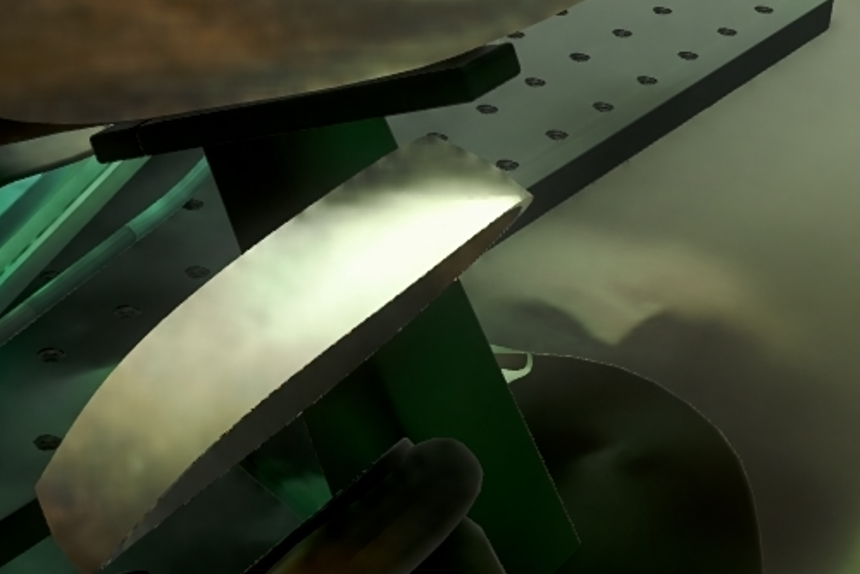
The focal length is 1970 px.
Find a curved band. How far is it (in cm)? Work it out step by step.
Position in the image: (242, 369)
Opposite edges: (45, 515), (488, 160)
Span in pixels = sqrt((488 - 45)^2 + (515 - 160)^2) = 568 px
Actual span ≈ 8.4 cm
Distance from the camera = focal length * actual span / span in pixels = 1970 * 8.4 / 568 = 29.1 cm
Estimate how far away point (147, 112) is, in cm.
29.9
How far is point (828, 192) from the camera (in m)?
0.594
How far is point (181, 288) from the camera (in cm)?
49.7
